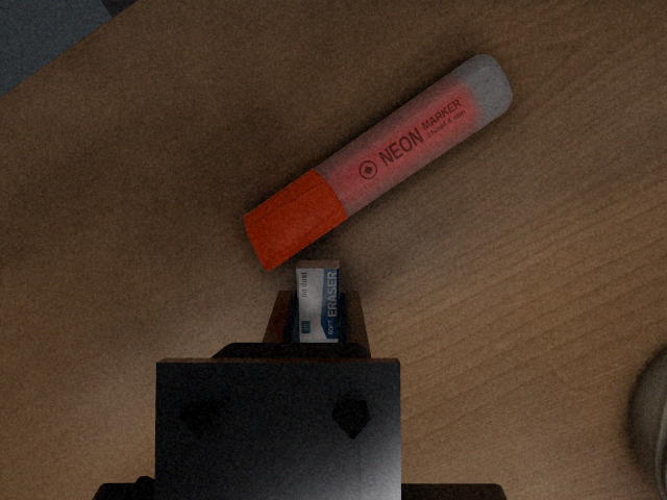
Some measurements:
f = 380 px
The orange highlighter at pixel (438,108) — depth?
=> 13.8 cm
Estimate, in the real 3D scene, the distance from the orange highlighter at pixel (438,108) to the spot at (386,310).
=> 9.0 cm
The spot at (223,79) and the spot at (540,313): which is further from the camera?
=> the spot at (540,313)
From where this photo was taken, how far away is the spot at (501,375)?
=> 18.5 cm
Depth reading at the spot at (425,419)?
=> 19.2 cm
Can you tell if the spot at (386,310) is closer to the camera than the spot at (304,110)? Answer yes or no.
=> no
